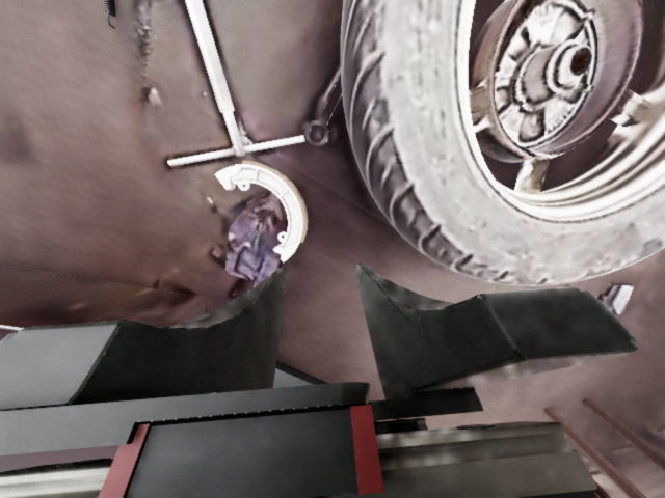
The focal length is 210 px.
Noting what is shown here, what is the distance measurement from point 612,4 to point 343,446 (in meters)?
0.39

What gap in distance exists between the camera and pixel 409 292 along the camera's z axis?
0.290 feet

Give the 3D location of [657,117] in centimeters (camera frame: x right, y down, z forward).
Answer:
(31.4, -12.7, 20.4)

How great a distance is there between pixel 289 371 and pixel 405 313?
0.972 feet

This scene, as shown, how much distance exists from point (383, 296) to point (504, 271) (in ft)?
0.51

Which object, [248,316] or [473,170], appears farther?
[473,170]

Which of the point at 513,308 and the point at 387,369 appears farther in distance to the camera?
the point at 387,369

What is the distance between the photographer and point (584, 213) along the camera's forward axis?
0.20m

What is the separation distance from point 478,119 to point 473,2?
0.10 metres

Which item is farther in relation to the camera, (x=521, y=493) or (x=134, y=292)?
(x=134, y=292)

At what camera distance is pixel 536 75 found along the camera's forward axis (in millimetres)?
195

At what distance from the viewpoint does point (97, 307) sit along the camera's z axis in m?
0.22

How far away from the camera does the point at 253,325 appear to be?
89mm

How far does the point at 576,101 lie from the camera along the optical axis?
227 mm

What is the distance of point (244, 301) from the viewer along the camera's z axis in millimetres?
91

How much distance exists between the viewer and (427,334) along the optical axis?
55mm

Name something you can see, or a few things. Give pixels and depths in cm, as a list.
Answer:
- off-white brake shoe [258,175]: 23.4 cm
- ring spanner [328,111]: 22.8 cm
- t-handle wrench [204,36]: 20.2 cm

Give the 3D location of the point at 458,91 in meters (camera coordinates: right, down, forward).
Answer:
(0.082, -0.102, 0.137)
